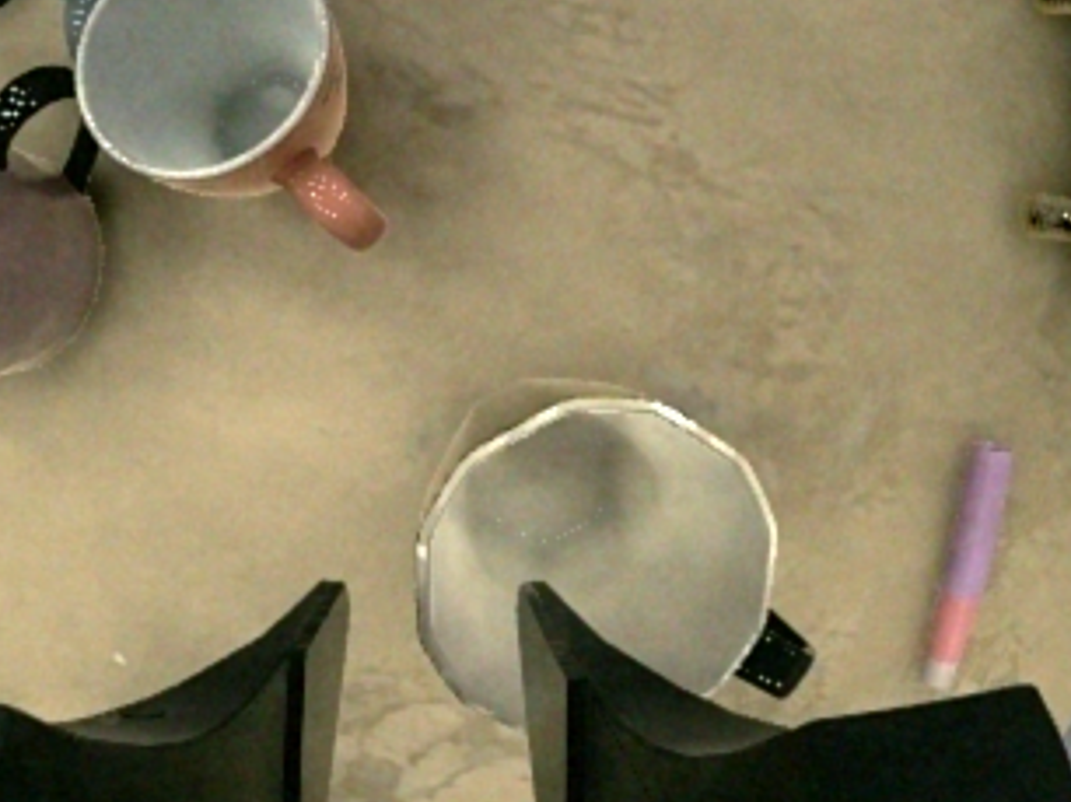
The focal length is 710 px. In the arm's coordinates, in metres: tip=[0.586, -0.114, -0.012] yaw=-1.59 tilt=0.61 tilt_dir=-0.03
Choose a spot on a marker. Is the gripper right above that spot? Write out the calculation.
Marker: pixel (946, 656)
Spot straight below the gripper: (434, 534)
Gap right in the image ≈ 0.236 m
Gap up in the image ≈ -0.094 m
Image right, in the arm's axes = (cos(yaw), sin(yaw)) = (cos(-1.59), sin(-1.59)) = (-0.019, -1.000)
Image up, in the arm's axes = (-sin(yaw), cos(yaw)) = (1.000, -0.019)
Move = gap right × image right + gap up × image up = 0.236 × (-0.019, -1.000) + (-0.094) × (1.000, -0.019) = (-0.098, -0.234) m
Target = tip + move = (0.586, -0.114) + (-0.098, -0.234) = (0.488, -0.348) m
Length of the move = √((-0.098)² + (-0.234)²) = 0.254 m
Lined up (within 0.02 m)? 0.254 ≥ 0.02, so no
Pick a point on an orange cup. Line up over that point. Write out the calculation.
Orange cup: pixel (264, 82)
Spot straight below the gripper: (434, 534)
Gap right in the image ≈ -0.063 m
Gap up in the image ≈ 0.136 m
Image right, in the arm's axes = (cos(yaw), sin(yaw)) = (cos(-1.59), sin(-1.59)) = (-0.019, -1.000)
Image up, in the arm's axes = (-sin(yaw), cos(yaw)) = (1.000, -0.019)
Move = gap right × image right + gap up × image up = -0.063 × (-0.019, -1.000) + 0.136 × (1.000, -0.019) = (0.137, 0.060) m
Target = tip + move = (0.586, -0.114) + (0.137, 0.060) = (0.723, -0.054) m
Length of the move = √(0.137² + 0.060²) = 0.150 m
Lined up before the move (within 0.02 m)? 0.150 ≥ 0.02, so no
